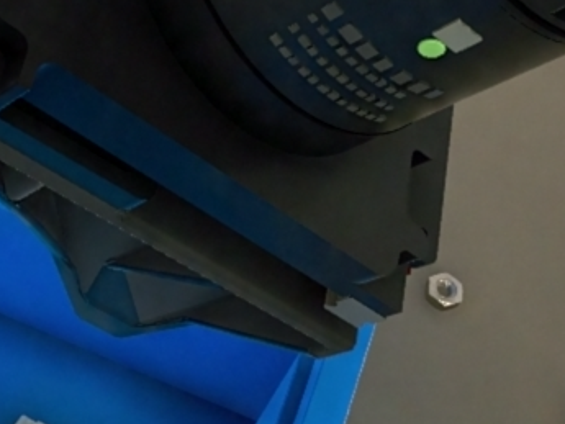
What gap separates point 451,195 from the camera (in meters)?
0.45

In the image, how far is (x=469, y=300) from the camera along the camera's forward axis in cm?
42.8

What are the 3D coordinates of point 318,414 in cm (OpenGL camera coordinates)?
(0.9, -5.0, -28.8)

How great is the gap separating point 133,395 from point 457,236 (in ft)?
0.48

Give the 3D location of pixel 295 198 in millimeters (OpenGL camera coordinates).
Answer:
(2, 2, -175)

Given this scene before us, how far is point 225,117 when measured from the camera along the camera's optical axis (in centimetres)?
17.0

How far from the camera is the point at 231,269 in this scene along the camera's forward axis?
0.19m

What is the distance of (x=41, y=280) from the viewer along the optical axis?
34.7cm

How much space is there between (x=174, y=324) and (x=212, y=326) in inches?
0.62

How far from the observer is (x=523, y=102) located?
49.2 cm

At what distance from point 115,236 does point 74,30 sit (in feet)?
0.25

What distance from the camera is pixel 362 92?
15.9 centimetres

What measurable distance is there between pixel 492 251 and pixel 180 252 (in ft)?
0.90

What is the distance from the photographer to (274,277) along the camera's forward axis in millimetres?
199

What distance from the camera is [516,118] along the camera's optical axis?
1.594 feet

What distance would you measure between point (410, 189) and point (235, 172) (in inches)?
1.87

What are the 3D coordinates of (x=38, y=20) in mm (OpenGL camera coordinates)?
(-31, 24, -150)

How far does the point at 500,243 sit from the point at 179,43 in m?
0.30
